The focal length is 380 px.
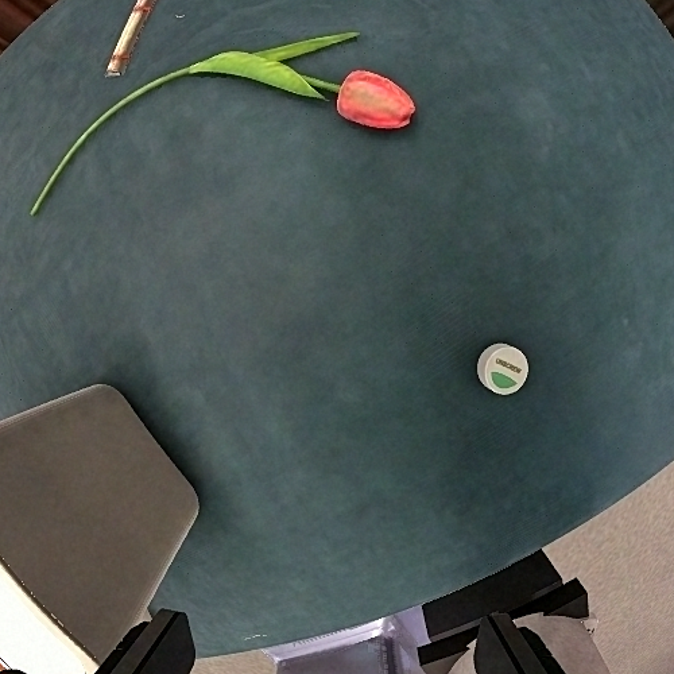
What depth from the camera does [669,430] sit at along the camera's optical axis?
233mm

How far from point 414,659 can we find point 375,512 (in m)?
0.410

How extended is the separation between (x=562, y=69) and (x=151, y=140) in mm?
313

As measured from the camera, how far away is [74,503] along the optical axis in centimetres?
14.3

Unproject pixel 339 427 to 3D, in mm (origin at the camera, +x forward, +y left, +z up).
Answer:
(240, -1, -59)

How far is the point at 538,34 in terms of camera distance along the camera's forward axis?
0.663 ft

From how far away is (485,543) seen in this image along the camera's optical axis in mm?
248

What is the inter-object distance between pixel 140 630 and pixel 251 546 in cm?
20.1

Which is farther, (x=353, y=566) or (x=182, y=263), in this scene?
(x=353, y=566)

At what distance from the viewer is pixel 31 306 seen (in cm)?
23.8

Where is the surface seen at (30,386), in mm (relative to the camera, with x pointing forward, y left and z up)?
(246, 264, -35)

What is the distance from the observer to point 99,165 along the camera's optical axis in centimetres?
22.5

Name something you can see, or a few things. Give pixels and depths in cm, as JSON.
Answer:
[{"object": "pink tulip", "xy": [363, 92], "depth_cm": 18.5}, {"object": "white cylinder", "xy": [510, 375], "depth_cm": 21.8}]

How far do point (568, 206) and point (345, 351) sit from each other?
0.614ft

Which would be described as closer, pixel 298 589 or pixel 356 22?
pixel 356 22

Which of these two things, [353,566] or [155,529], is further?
[353,566]

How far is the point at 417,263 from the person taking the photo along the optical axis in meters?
0.227

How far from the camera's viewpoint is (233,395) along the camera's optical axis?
9.46 inches
